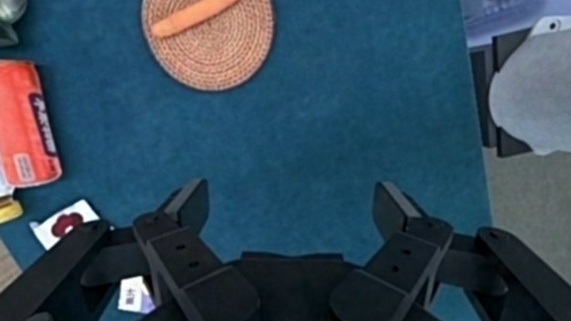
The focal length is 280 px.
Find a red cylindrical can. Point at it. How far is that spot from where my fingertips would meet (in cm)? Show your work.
Where the fingertips would meet: pixel (291, 194), depth ≈ 15.3 cm
Red cylindrical can: pixel (17, 108), depth ≈ 33.1 cm
Ahead = object depth − fingertip depth = 33.1 − 15.3 = 17.8 cm
Right of the fingertips ≈ -31.4 cm
Down from the fingertips ≈ -7.5 cm
Straight-line distance = √(ahead² + right² + down²) = √(17.8² + (-31.4)² + (-7.5)²) = 36.9 cm
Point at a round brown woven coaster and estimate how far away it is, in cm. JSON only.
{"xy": [224, 37], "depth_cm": 35.9}
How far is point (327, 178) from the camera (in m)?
0.42
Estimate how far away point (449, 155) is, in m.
0.42
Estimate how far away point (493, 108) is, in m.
0.39
